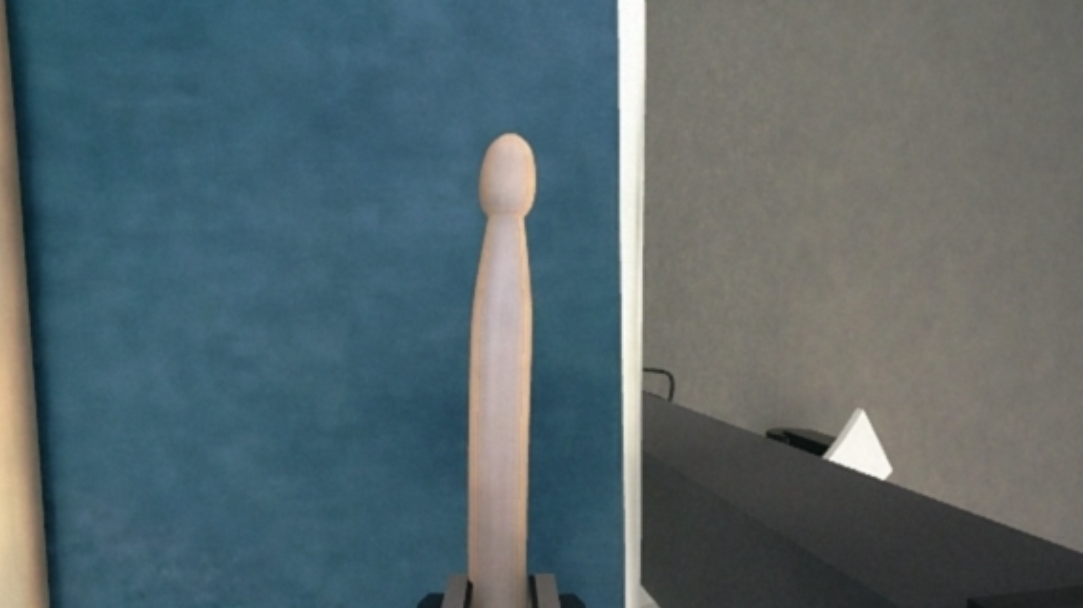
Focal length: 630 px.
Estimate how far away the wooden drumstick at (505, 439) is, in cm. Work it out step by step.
Physical size: about 1.4 cm
Edges: (469, 439), (527, 440)
Size in pixels = sqrt((527 - 469)^2 + (440 - 439)^2) = 58 px
Distance from the camera = focal length * physical size / size in pixels = 630 * 1.4 / 58 = 15.2 cm
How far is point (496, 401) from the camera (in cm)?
14.7
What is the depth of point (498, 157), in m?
0.14
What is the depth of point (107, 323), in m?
0.20
